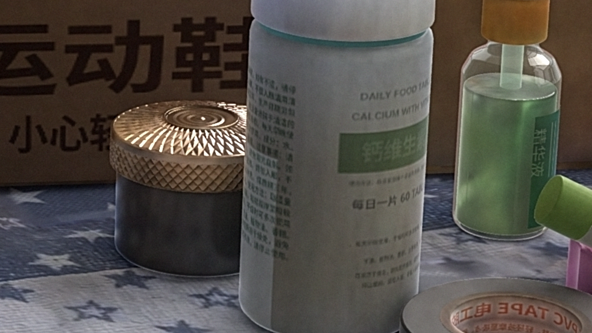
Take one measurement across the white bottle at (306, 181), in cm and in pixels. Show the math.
Real size ≈ 4.9 cm
Edges: (243, 178), (424, 187)
Size in pixels = √((424 − 243)² + (187 − 178)²) = 181 px
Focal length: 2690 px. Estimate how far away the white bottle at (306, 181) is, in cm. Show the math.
Distance from the camera = focal length × real size / size in pixels = 2690 × 4.9 / 181 = 72.8 cm
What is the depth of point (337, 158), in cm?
70.7
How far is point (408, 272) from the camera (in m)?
0.73
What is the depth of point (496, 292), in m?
0.73
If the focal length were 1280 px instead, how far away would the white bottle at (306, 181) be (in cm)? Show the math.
Distance from the camera = focal length × real size / size in pixels = 1280 × 4.9 / 181 = 34.7 cm
